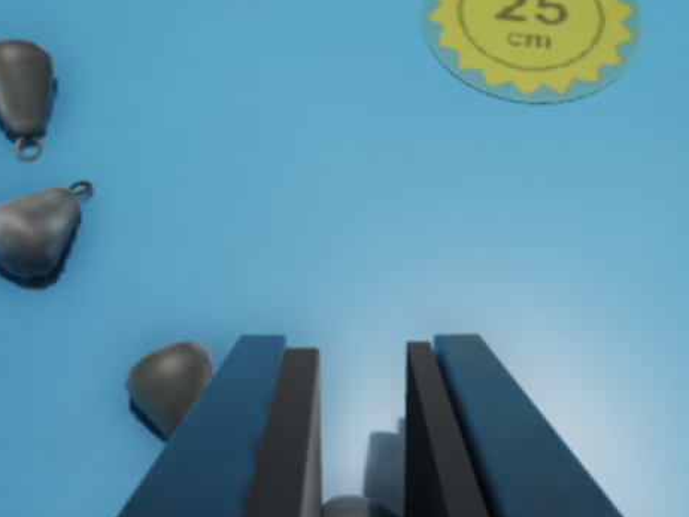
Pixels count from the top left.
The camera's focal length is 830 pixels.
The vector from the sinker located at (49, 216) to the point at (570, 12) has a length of 2.8 in.
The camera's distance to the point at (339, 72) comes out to 4.2 in.
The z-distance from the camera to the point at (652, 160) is 3.9 in.
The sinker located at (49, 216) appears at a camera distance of 3.5 in.
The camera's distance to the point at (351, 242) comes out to 3.7 in.
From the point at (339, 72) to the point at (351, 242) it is 1.0 in.
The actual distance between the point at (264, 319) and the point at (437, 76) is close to 1.5 in.
